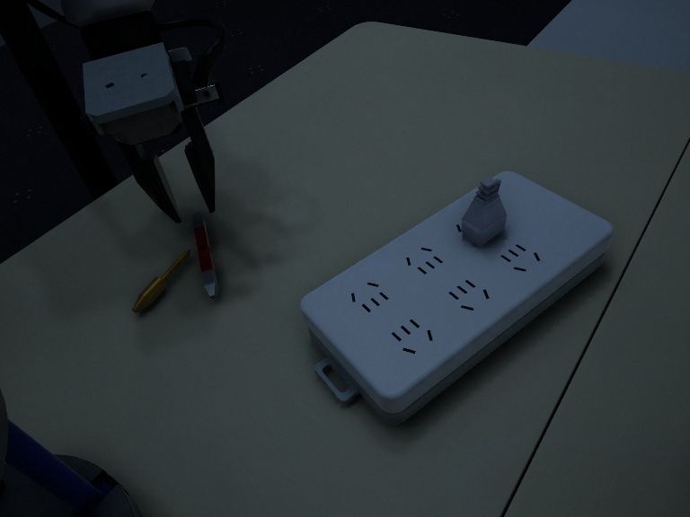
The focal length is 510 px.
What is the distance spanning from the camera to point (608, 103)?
17.72 inches

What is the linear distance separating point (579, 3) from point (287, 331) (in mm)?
776

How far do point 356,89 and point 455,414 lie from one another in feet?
1.205

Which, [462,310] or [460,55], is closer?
[462,310]

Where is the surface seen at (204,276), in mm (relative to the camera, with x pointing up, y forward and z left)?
(-12, 353, 97)

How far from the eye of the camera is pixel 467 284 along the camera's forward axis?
28.8 centimetres

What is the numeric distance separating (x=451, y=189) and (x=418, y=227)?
8.5 centimetres

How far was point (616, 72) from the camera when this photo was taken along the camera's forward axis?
1.591 ft

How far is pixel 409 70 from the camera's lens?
1.775ft

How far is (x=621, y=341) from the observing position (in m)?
0.286

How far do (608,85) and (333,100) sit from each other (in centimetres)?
25.8

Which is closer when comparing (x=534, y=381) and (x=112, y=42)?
(x=534, y=381)

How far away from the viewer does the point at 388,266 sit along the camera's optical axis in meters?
0.306

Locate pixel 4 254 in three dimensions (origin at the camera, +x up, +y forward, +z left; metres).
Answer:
(0.013, 1.649, 1.099)

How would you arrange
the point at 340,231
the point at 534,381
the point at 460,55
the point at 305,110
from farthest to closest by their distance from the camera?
the point at 460,55 > the point at 305,110 > the point at 340,231 > the point at 534,381

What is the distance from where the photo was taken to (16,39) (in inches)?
42.79

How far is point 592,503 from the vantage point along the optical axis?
9.07 inches
